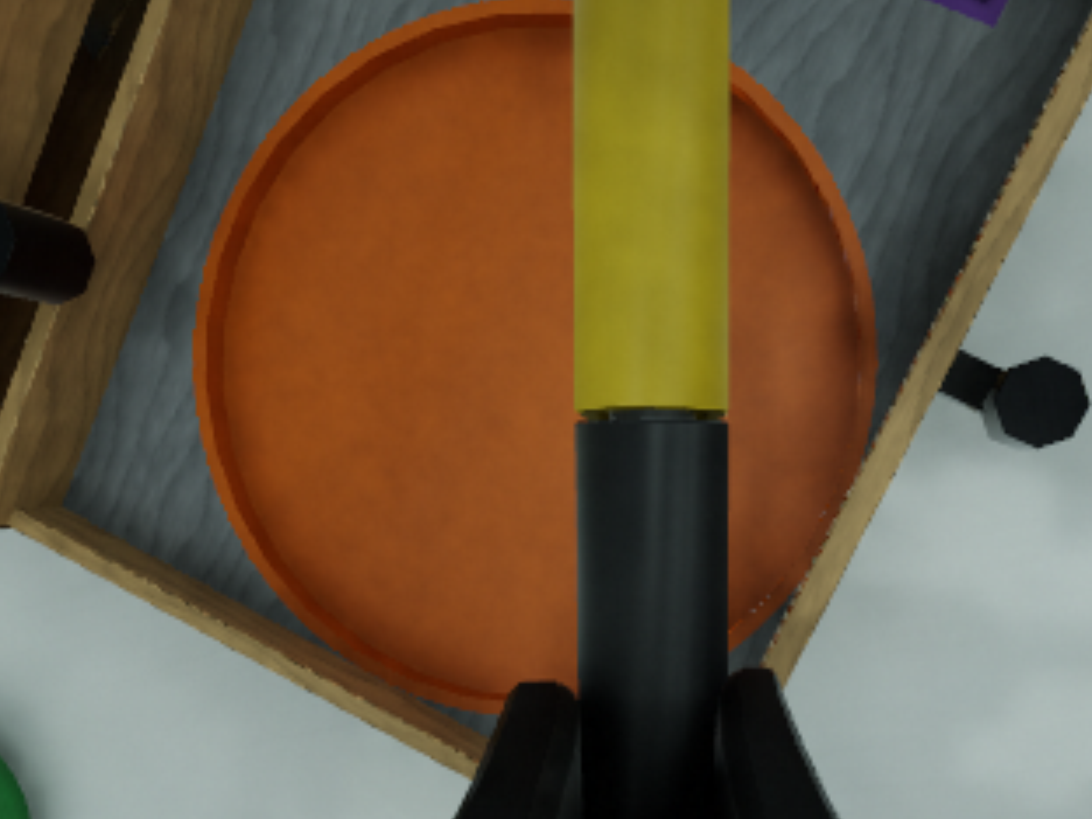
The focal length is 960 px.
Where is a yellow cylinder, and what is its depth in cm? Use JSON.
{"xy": [642, 285], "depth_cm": 8.3}
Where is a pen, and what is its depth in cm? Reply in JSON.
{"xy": [663, 628], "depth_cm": 8.6}
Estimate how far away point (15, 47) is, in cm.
16.0
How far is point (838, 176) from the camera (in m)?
0.172
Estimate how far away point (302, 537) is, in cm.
20.1
